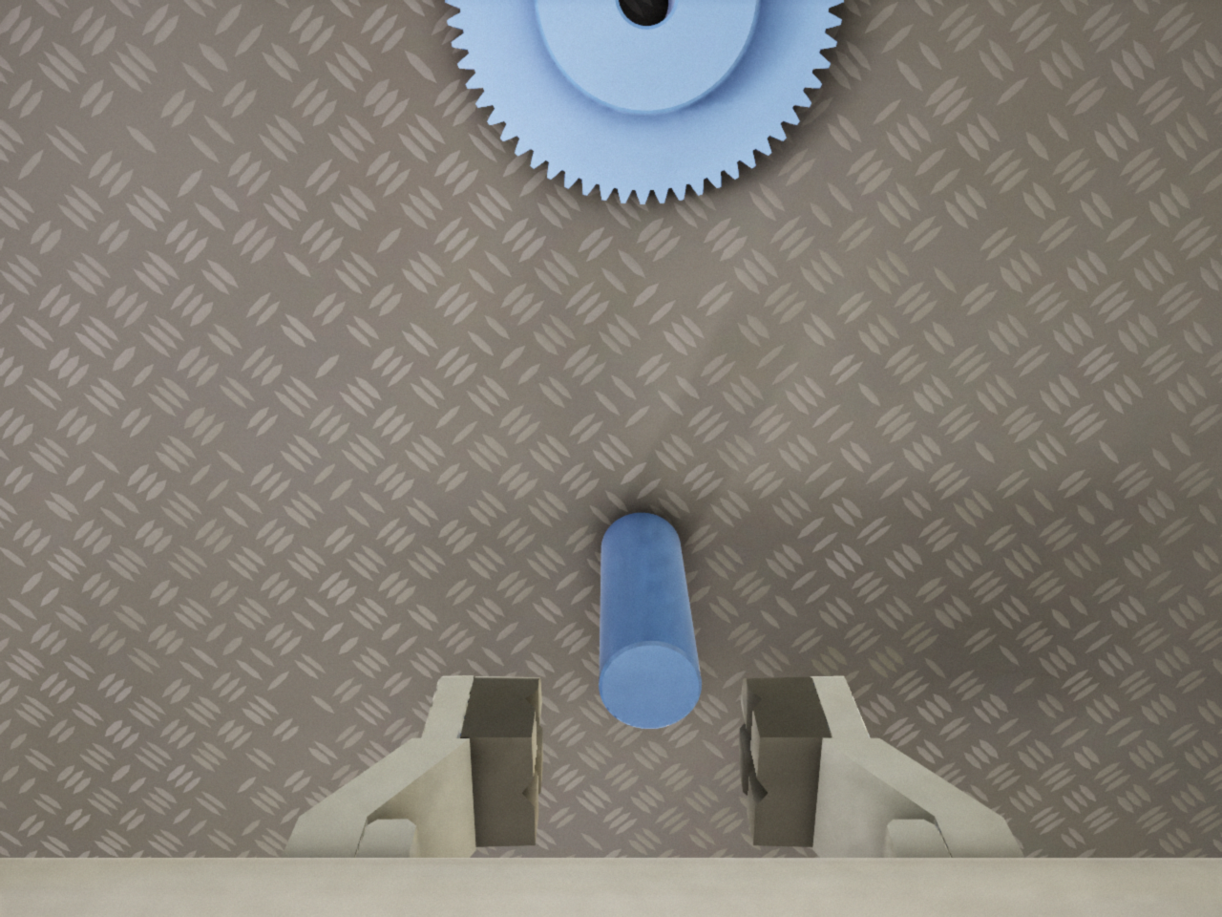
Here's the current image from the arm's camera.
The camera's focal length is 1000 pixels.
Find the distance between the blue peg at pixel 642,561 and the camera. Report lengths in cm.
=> 18 cm
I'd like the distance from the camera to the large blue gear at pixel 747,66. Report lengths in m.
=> 0.16 m
